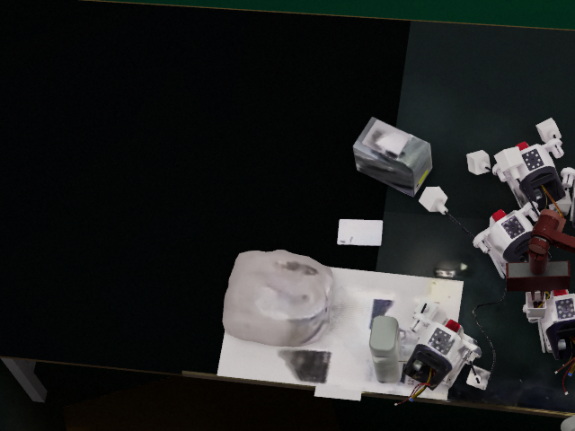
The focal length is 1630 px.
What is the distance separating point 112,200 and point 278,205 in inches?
19.60

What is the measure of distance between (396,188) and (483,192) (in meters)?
0.25

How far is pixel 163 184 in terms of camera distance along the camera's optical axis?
4824 millimetres

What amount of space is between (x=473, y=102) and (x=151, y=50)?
3.326ft

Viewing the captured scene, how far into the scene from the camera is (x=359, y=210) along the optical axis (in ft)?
15.44

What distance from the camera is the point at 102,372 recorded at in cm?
540.7

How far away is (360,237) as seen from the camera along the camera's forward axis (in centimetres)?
466.1

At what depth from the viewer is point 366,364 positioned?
14.733 ft

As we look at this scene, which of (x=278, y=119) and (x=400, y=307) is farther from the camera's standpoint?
(x=278, y=119)

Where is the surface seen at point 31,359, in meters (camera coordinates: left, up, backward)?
(0.727, -0.410, -4.637)

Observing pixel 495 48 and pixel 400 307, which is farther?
pixel 495 48

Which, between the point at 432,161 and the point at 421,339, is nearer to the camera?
the point at 421,339

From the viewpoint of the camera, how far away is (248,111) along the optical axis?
4900mm

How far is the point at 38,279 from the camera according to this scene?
15.528 ft

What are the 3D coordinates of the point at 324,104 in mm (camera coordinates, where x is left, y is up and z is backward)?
(-112, 332, -4878)

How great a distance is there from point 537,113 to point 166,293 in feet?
3.95

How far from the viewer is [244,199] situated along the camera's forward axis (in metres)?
4.77
